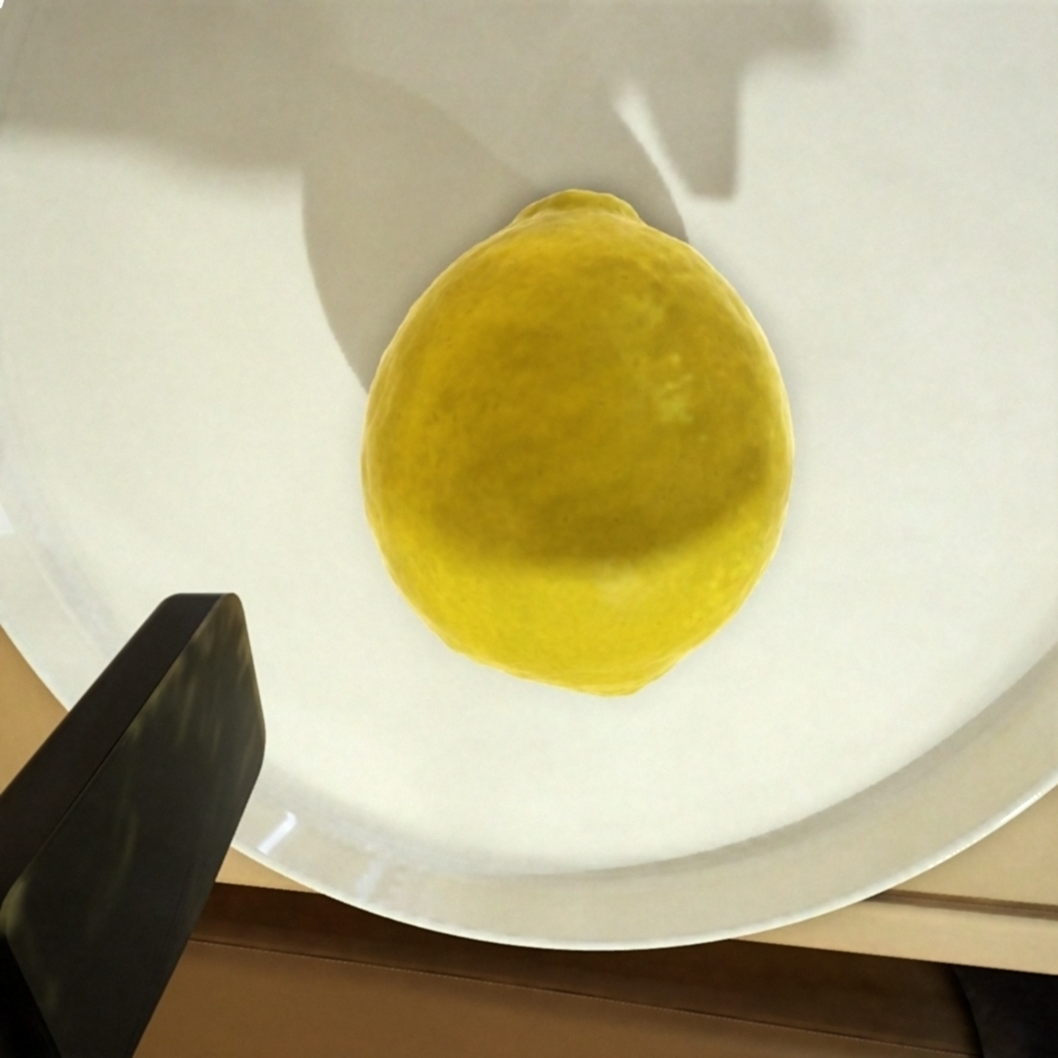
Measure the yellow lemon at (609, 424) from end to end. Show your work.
Actual span ≈ 6.3 cm
Edges: (412, 610), (741, 300)
Span in the image = √((741 − 412)² + (610 − 300)²) = 452 px
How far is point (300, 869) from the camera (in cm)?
19.7
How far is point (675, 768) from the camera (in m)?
0.18
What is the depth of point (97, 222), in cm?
16.2
